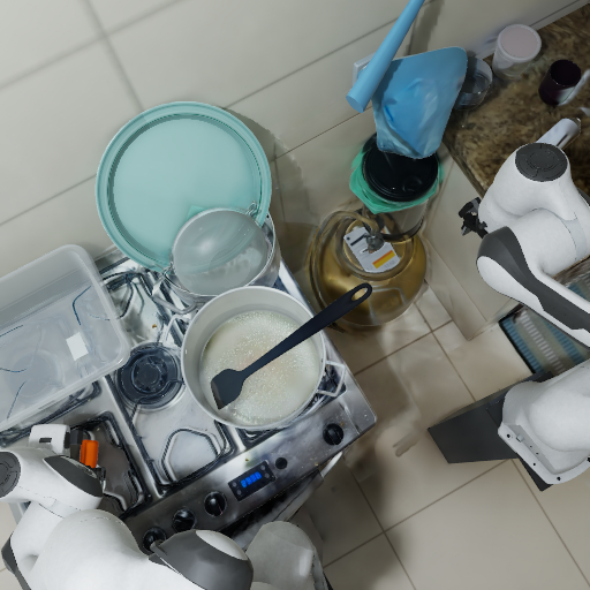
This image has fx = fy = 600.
Work out how far the clear plastic box near (43, 311) is from the camera's viewpoint. In feet, please. Just the number. 4.5
Depth difference? the pale plastic tub near (515, 39) vs. the blue plastic bag near (414, 116). In feet, please. Just the number. 0.8
point (556, 361) further from lens than point (387, 263) yes
Depth of point (270, 341) from the viewer (feet)? Just the number. 4.3
